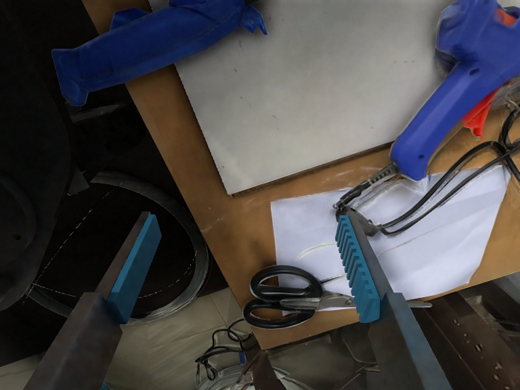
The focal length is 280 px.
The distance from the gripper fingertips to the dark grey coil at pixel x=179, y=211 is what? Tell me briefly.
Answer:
377 mm from the fingertips.
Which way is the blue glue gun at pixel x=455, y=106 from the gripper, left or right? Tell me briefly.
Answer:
Right!
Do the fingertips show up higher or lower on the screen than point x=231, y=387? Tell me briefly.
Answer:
The fingertips are higher in the frame.
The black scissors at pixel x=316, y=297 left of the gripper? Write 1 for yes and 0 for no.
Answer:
0
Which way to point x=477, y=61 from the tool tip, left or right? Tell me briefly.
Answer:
Right!
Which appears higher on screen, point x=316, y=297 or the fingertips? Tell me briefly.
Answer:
The fingertips are higher in the photo.
